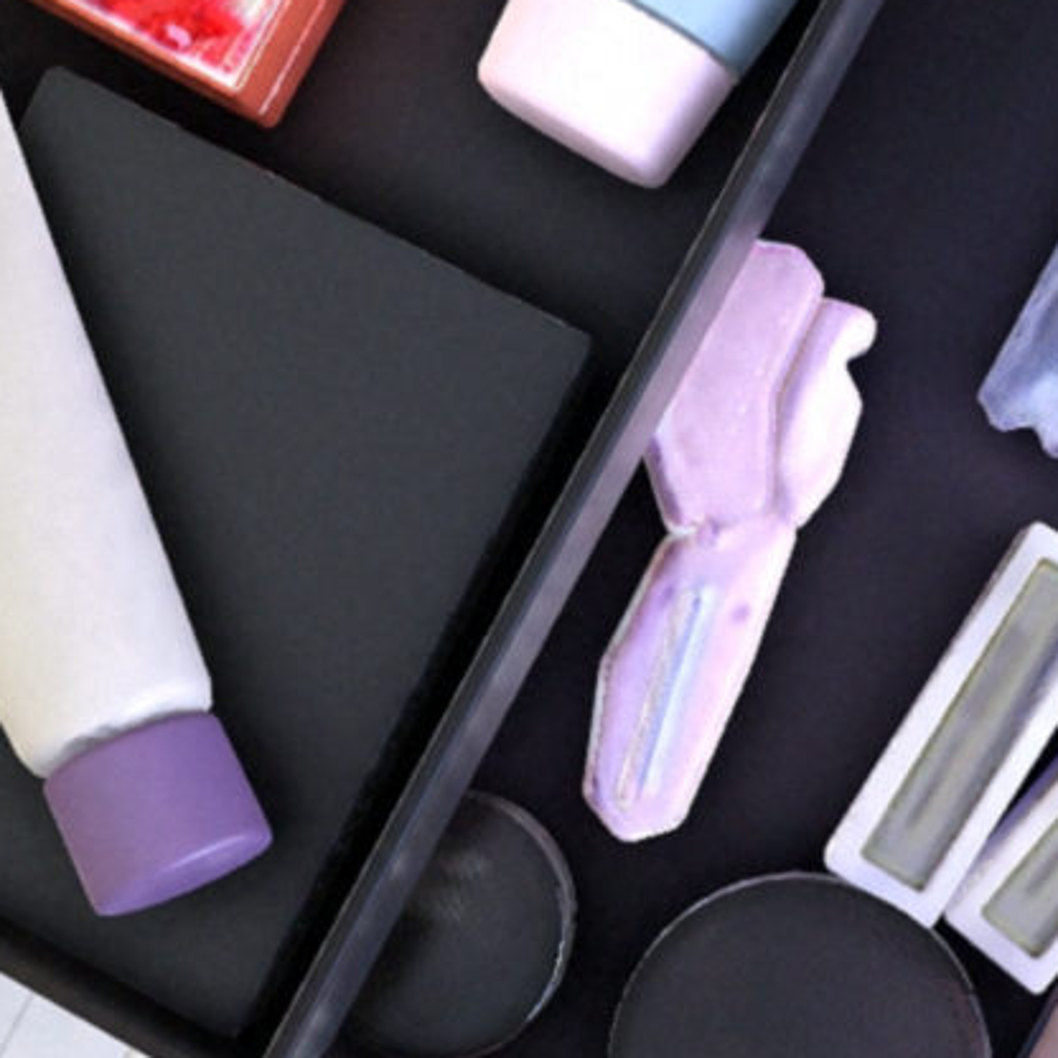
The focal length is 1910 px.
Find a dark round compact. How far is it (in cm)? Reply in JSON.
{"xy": [736, 1018], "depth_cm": 30.2}
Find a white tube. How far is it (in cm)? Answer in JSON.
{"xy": [69, 545], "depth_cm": 26.5}
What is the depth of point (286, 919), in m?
0.284
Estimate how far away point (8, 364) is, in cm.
27.3
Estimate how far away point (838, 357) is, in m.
0.312
